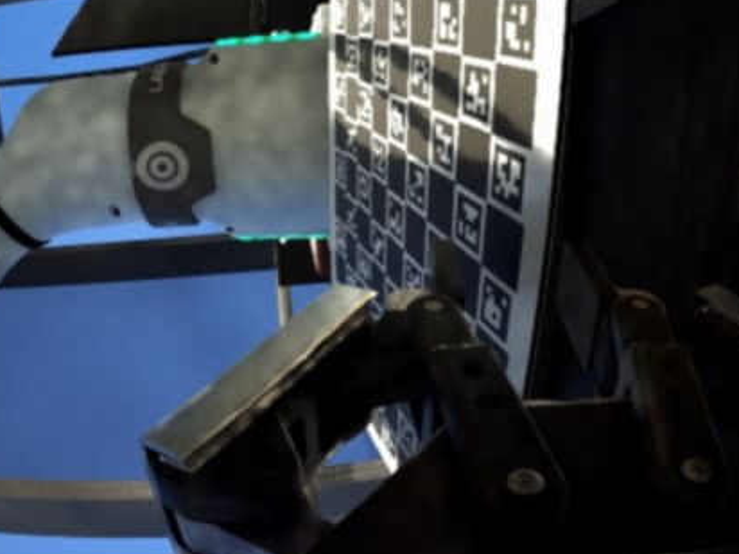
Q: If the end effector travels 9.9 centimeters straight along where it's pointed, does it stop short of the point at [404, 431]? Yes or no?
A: No
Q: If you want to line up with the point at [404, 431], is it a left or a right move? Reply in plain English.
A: The point at [404, 431] lies to the gripper's left.
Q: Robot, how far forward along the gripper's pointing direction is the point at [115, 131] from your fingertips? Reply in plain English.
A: In the pointing direction, the distance still to close between the jaws and the point at [115, 131] is 17.9 centimeters.
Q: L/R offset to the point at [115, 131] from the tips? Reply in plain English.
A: The left/right displacement of the point at [115, 131] relative to the tool tip is 21.7 centimeters to the left.
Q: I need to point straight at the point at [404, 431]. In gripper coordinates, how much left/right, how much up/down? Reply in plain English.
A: In the gripper's frame, pointing the fingers straight at the point at [404, 431] calls for a shift of 3.1 centimeters to the left and 10.8 centimeters down.
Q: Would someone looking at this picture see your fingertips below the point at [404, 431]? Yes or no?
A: No.
